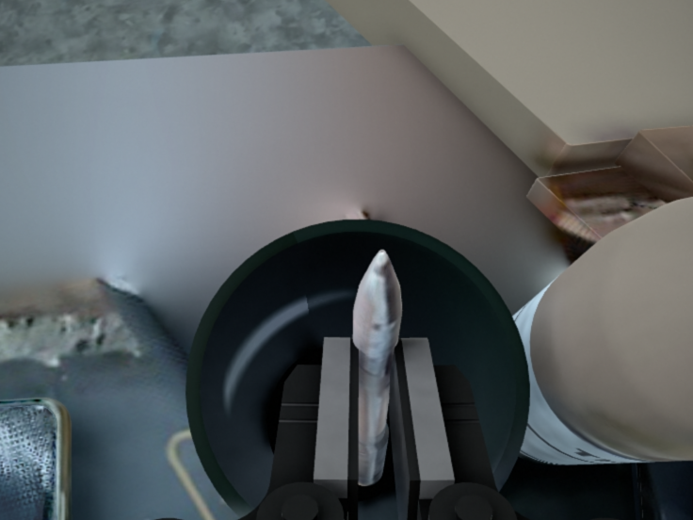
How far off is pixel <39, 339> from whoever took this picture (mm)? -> Maybe 294 millimeters.
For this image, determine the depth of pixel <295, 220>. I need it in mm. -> Somewhere near 314 millimeters.
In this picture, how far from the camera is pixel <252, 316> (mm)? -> I'd say 204 millimeters.
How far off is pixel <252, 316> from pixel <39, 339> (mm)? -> My estimate is 138 millimeters.
